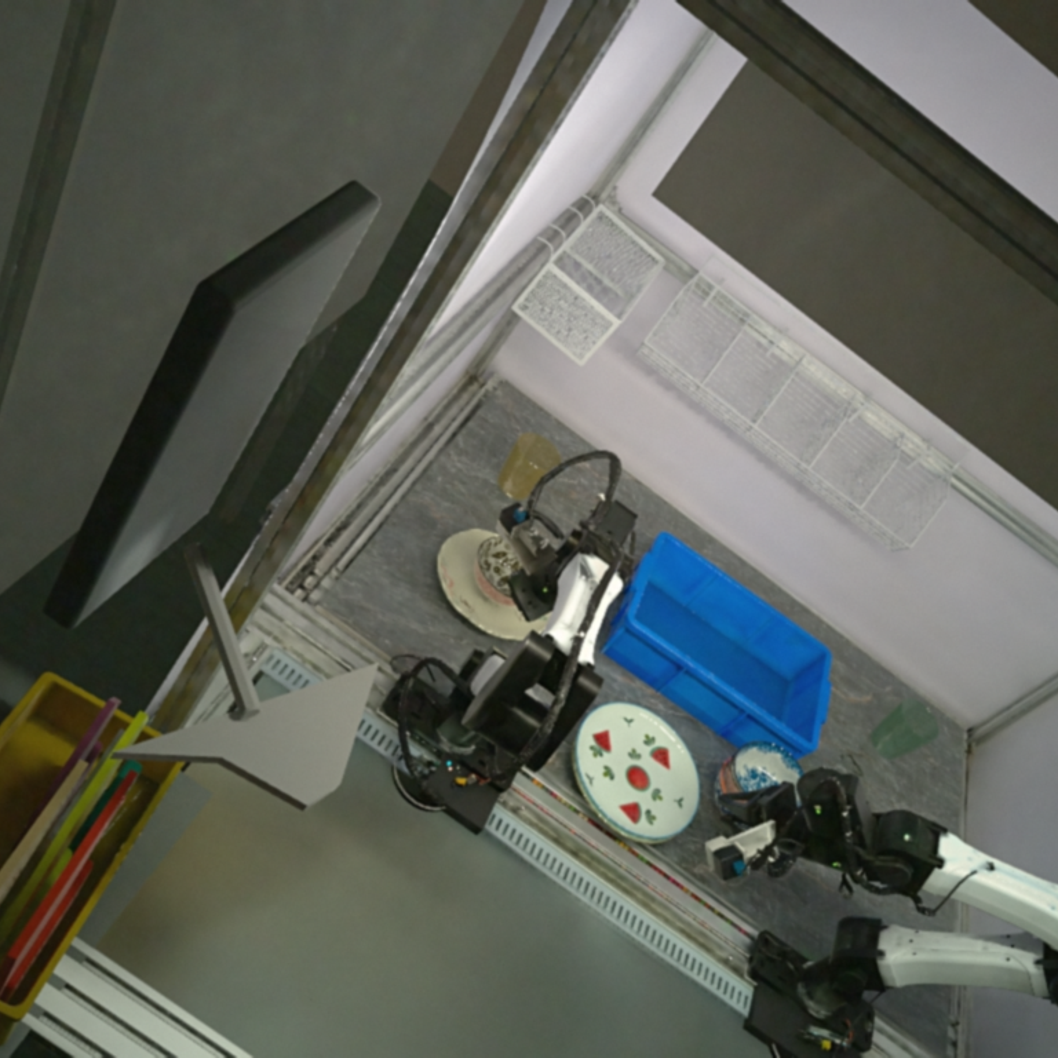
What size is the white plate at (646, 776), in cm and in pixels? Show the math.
True size ≈ 20.7 cm
Edges: (595, 708), (678, 833)
Size in pixels = √((678 − 595)² + (833 − 708)²) = 150 px
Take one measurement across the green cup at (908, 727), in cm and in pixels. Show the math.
True size ≈ 11.4 cm
Edges: (877, 751), (930, 712)
Size in pixels = √((930 − 877)² + (751 − 712)²) = 66 px
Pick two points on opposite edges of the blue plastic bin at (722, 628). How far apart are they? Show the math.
True size ≈ 37.5 cm
Edges: (627, 588), (821, 725)
Size in pixels = √((821 − 627)² + (725 − 588)²) = 237 px
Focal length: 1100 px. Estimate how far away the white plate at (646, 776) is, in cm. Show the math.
Depth = focal length × true size / size in pixels = 1100 × 20.7 / 150 = 151.8 cm
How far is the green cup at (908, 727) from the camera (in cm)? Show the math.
Depth = focal length × true size / size in pixels = 1100 × 11.4 / 66 = 190.0 cm
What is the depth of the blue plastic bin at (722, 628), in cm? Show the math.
Depth = focal length × true size / size in pixels = 1100 × 37.5 / 237 = 174.1 cm
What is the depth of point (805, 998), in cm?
146.9
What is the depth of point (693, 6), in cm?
63.2
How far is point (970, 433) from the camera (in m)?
0.731
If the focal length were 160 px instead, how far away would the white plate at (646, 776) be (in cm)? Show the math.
Depth = focal length × true size / size in pixels = 160 × 20.7 / 150 = 22.1 cm
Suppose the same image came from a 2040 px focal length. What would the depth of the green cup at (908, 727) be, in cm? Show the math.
Depth = focal length × true size / size in pixels = 2040 × 11.4 / 66 = 352.4 cm
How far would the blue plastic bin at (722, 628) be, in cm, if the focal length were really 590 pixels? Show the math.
Depth = focal length × true size / size in pixels = 590 × 37.5 / 237 = 93.4 cm
